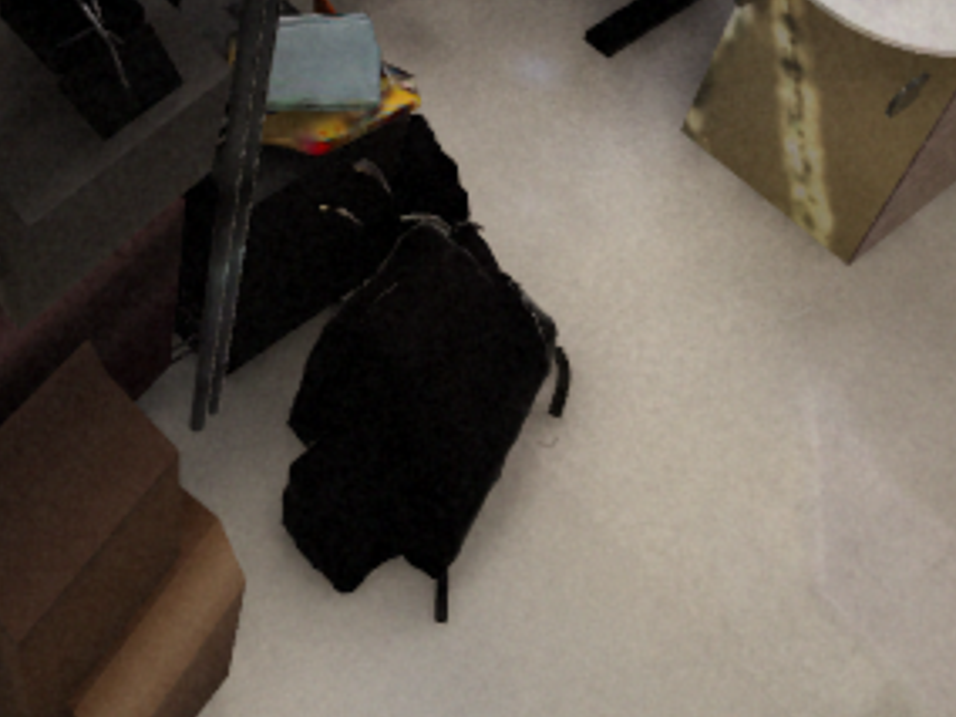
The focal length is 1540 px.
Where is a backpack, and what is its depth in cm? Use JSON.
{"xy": [446, 371], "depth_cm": 214.7}
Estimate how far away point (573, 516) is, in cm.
236.8
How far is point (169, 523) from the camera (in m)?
1.829
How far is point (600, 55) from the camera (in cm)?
305.5
